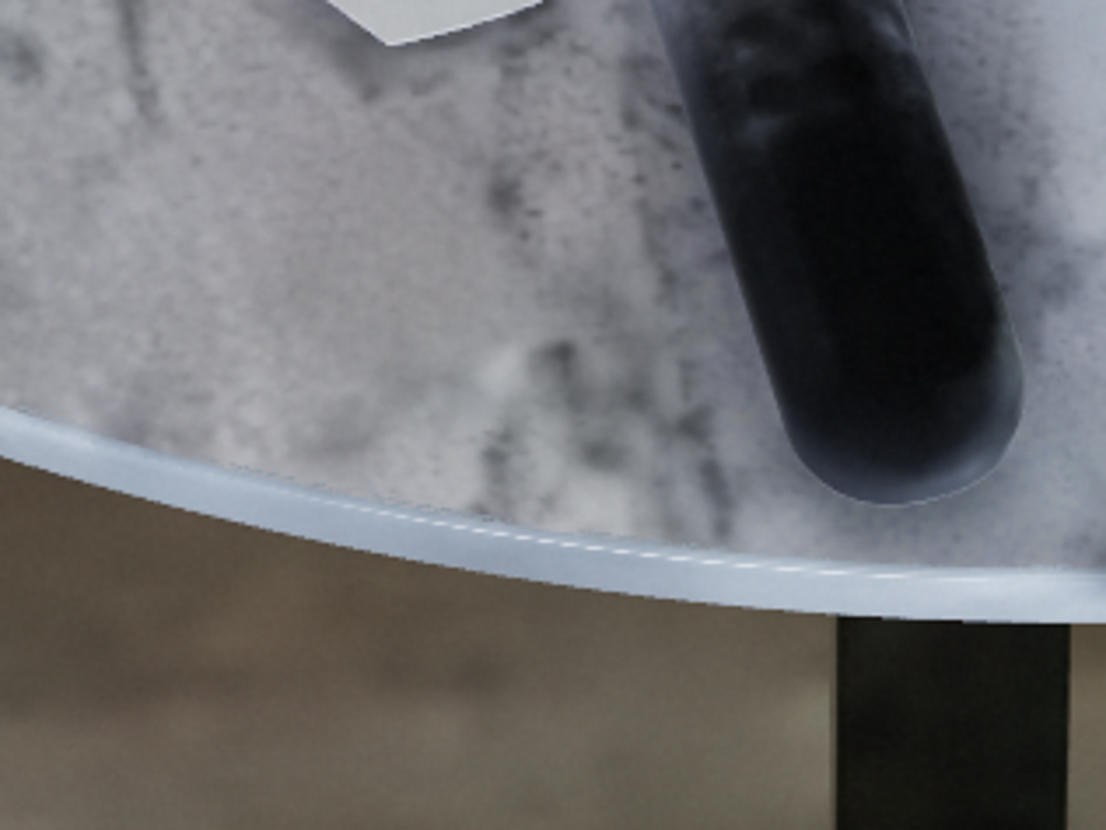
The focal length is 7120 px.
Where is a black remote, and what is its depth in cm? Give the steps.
Position in the image: (817, 183)
Edge pixels: (732, 269), (969, 193)
Apparent size = sqrt((969 - 732)^2 + (269 - 193)^2) = 249 px
Actual size: about 3.9 cm
Distance from the camera = focal length * actual size / apparent size = 7120 * 3.9 / 249 = 111.5 cm
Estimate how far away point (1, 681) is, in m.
1.885
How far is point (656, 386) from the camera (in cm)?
111.7
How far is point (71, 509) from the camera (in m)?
1.905
